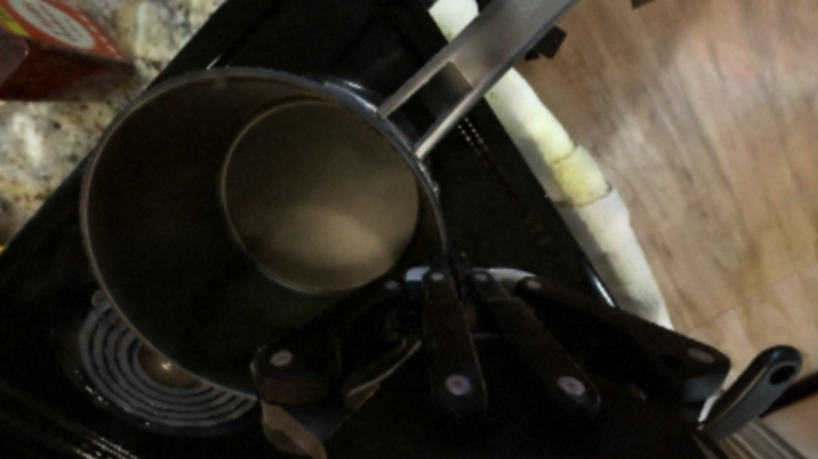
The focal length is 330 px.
> How far does the arm still need to advance before the fingertips are even with the spice bottle at (x=38, y=54)?
89 mm.
> Is the target, the spice bottle at (x=38, y=54), left or right of where the fingers are?
Left.
